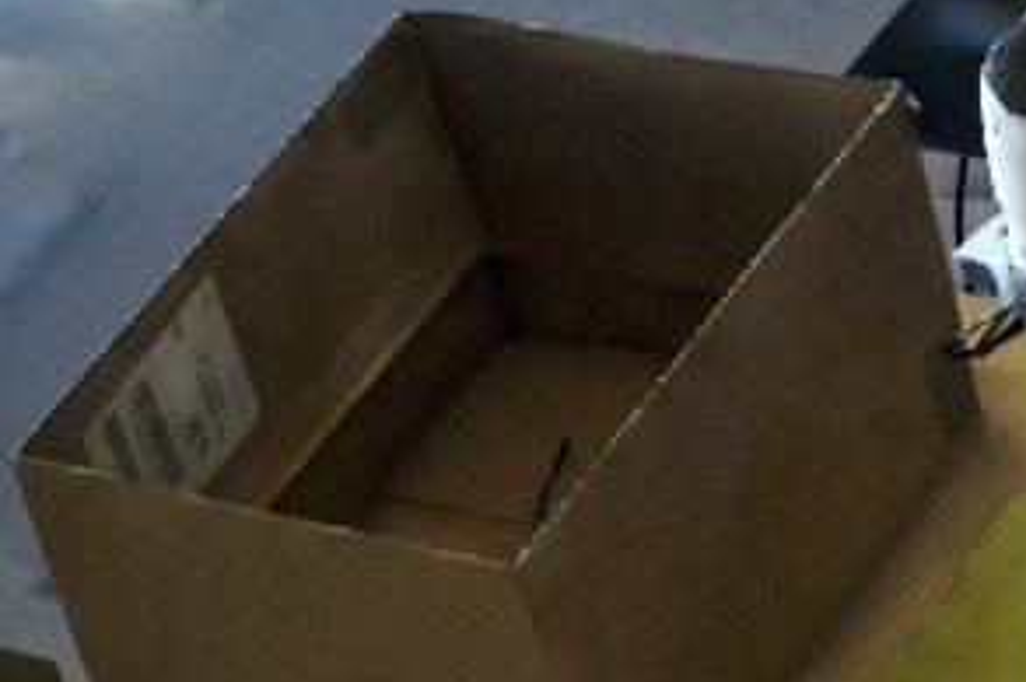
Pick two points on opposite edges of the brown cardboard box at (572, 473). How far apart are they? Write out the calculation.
Physical size ≈ 44.3 cm
Edges: (218, 216), (814, 650)
Size in pixels = √((814 − 218)² + (650 − 216)²) = 737 px
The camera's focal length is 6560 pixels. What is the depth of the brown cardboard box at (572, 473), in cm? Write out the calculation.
Depth = focal length × physical size ÷ size in pixels = 6560 × 44.3 ÷ 737 = 394.3 cm
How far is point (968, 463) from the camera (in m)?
4.027
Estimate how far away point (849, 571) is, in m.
3.929
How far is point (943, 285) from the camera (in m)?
3.978
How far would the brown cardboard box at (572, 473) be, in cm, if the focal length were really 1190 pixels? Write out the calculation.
Depth = focal length × physical size ÷ size in pixels = 1190 × 44.3 ÷ 737 = 71.5 cm
